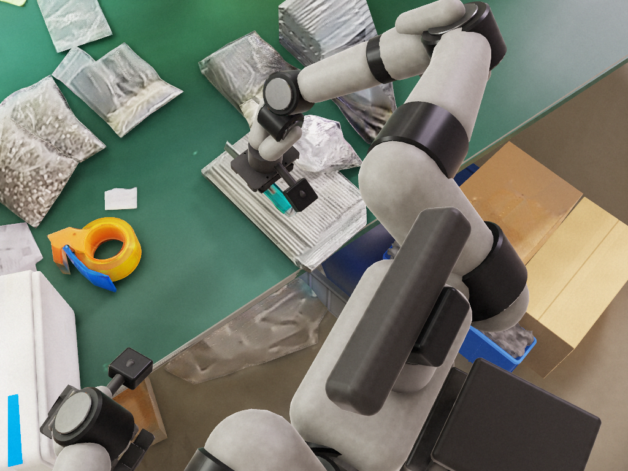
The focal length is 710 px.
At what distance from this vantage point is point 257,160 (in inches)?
44.45

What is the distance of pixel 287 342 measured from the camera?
6.369ft

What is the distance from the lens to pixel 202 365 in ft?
6.33

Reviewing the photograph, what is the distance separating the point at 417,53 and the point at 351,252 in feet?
3.99

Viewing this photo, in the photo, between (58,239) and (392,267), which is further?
(58,239)

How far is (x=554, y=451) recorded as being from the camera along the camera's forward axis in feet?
2.12

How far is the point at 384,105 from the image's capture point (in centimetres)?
136.3

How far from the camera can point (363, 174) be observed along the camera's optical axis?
0.68 metres

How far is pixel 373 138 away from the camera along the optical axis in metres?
1.37

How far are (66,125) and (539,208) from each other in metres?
1.18

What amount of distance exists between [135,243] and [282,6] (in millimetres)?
555

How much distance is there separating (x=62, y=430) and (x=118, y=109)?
33.27 inches

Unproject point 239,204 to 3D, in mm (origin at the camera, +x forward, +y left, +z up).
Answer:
(1303, 137, 57)

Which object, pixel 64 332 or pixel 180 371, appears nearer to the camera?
pixel 64 332

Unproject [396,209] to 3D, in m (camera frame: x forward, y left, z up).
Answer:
(0.667, -0.078, 0.025)

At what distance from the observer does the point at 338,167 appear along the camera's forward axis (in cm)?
132.2
